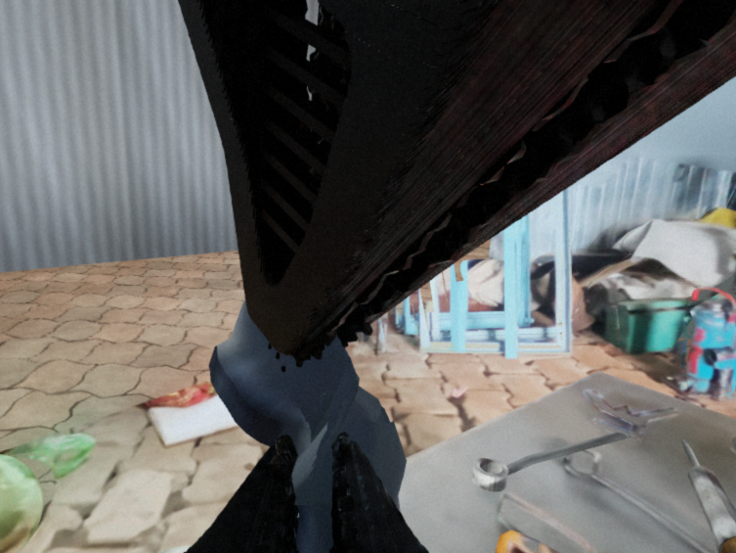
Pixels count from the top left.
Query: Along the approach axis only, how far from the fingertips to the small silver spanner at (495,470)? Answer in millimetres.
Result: 254
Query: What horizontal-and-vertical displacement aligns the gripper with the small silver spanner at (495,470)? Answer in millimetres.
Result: right by 148 / down by 255
